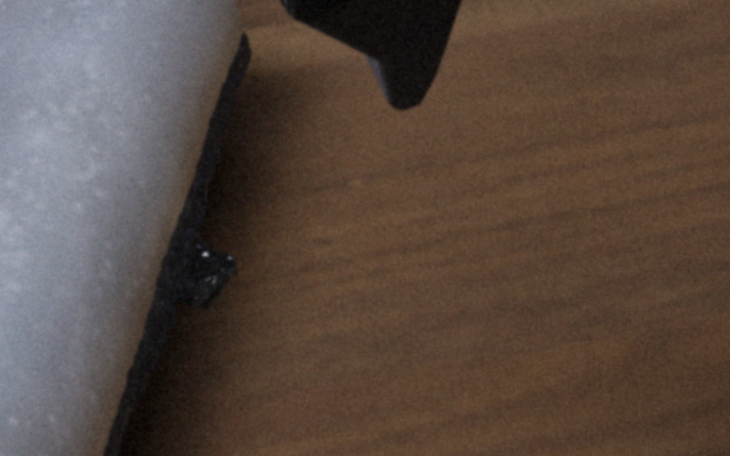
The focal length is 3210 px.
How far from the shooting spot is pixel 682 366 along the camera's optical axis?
523 mm

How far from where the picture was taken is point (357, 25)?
13.02 inches

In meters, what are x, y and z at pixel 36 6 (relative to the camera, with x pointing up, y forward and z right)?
(0.037, 0.532, -0.055)

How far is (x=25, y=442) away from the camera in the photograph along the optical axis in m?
0.468

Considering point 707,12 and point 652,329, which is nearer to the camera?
point 652,329

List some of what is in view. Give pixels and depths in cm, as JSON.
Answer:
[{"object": "long whitish cylinder", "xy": [94, 42], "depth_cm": 52.4}]

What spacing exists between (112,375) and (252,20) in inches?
4.90

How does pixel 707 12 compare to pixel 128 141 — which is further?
pixel 707 12

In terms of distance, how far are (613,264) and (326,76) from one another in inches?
2.84

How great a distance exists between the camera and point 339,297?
1.775 feet

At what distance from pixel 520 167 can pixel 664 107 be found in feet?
0.096

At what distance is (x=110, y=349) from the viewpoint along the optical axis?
49.0cm

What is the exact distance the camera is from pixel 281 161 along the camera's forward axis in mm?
567

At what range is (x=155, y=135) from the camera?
20.44 inches

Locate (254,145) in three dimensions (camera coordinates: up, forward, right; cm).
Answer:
(1.5, 57.1, -2.0)

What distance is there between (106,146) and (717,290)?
0.106m

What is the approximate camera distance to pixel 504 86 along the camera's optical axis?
57.7 centimetres
